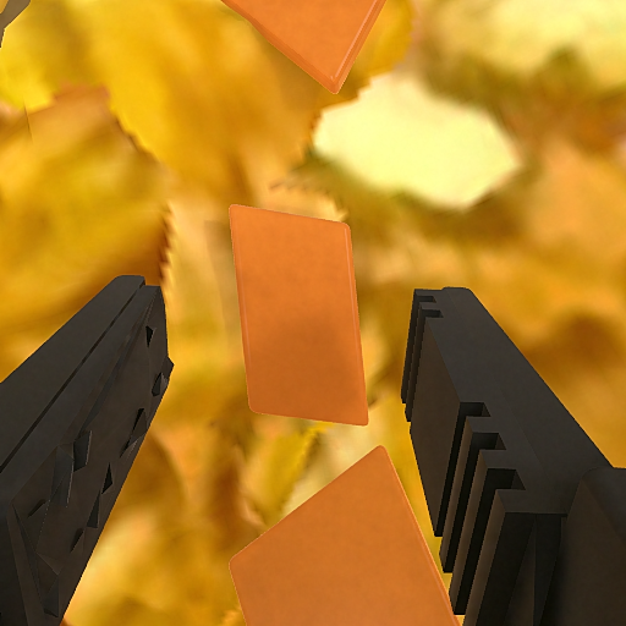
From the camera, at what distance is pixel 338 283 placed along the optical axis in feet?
0.287

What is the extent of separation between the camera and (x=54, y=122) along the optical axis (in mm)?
84

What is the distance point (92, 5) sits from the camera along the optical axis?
0.295 ft

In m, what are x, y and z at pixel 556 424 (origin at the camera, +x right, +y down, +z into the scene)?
(0.020, 0.009, 0.043)

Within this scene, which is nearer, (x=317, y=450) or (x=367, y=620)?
(x=367, y=620)

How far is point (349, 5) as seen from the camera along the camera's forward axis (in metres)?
0.086

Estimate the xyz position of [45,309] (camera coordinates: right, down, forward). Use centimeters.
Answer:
(-4.3, 0.0, 8.6)

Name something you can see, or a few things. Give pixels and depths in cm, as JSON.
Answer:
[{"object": "carrot slice", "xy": [297, 369], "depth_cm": 8.7}]

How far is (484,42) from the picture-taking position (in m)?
0.092

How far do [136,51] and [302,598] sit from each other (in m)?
0.090

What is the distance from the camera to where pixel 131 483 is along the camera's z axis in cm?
9.7

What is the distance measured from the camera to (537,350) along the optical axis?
0.087 m

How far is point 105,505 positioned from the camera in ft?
0.164

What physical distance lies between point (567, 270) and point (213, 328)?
58 millimetres

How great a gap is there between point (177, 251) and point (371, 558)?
0.059m
